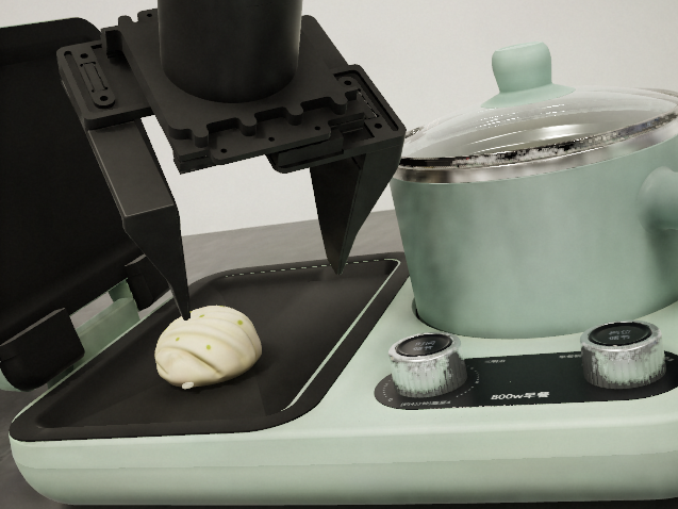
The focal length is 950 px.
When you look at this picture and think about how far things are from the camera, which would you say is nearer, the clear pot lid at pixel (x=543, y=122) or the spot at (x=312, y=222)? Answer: the clear pot lid at pixel (x=543, y=122)
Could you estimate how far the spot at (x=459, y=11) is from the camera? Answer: 955 mm
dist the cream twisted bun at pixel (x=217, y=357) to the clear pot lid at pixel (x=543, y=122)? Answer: 201 mm
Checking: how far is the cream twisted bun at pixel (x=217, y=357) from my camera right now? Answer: 492 mm
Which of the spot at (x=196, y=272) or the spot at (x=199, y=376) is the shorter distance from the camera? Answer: the spot at (x=199, y=376)
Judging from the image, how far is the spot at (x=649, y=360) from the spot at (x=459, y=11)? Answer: 640 mm
